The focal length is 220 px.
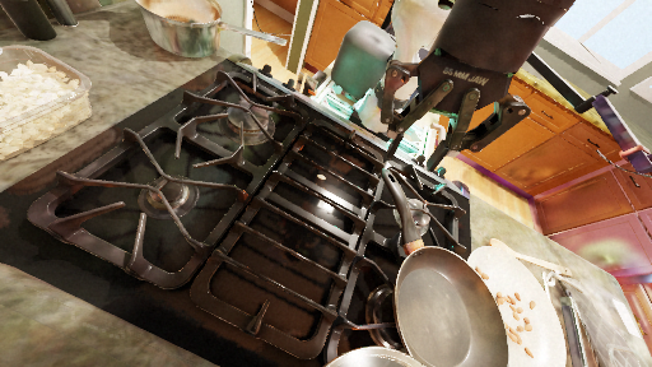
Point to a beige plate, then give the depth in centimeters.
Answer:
(512, 274), 53.5 centimeters

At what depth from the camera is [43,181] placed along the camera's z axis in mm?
324

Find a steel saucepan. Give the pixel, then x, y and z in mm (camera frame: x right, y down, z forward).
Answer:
(184, 33), at (-326, -343, 498)

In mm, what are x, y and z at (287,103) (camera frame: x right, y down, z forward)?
(-97, -199, 542)

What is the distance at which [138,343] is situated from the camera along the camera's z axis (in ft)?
0.520

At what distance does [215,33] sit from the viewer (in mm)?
549

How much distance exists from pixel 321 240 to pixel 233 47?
114.1 centimetres

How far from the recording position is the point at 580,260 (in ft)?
2.197

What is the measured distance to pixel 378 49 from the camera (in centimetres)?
76.5

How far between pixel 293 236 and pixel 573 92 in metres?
0.901

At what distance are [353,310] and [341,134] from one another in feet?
1.282

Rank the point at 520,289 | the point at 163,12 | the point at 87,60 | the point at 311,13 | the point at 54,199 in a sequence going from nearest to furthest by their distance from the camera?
the point at 54,199
the point at 87,60
the point at 520,289
the point at 163,12
the point at 311,13

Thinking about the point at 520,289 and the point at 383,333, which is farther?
the point at 520,289

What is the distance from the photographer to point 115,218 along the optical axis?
1.084 ft

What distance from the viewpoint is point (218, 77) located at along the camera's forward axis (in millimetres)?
496

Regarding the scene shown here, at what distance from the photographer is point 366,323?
374mm

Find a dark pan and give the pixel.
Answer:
[434, 321]

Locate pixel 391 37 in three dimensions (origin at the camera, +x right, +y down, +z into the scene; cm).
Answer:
(24.9, -55.4, 82.5)

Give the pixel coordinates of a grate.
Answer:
[327, 317]

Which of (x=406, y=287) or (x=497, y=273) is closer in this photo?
(x=406, y=287)

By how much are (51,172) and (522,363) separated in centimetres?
88.5
